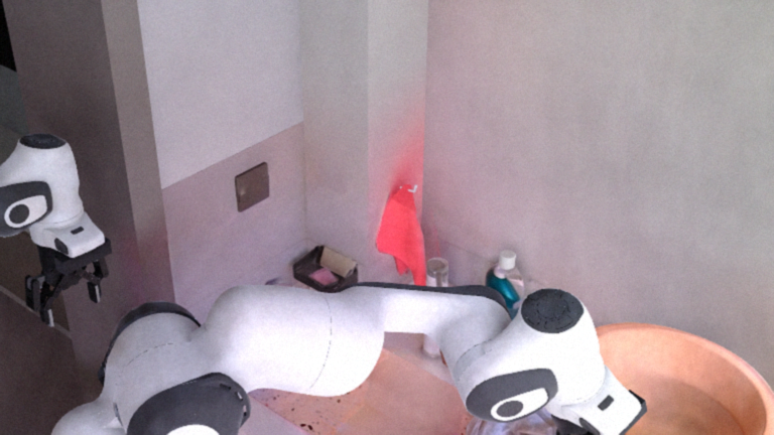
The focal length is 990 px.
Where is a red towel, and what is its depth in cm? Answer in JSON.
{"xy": [400, 230], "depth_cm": 216.7}
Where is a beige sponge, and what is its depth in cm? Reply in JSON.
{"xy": [330, 257], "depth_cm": 222.9}
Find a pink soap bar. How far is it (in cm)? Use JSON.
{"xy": [326, 277], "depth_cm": 219.8}
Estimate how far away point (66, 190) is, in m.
1.560
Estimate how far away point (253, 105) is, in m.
1.987
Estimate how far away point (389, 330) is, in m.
1.190
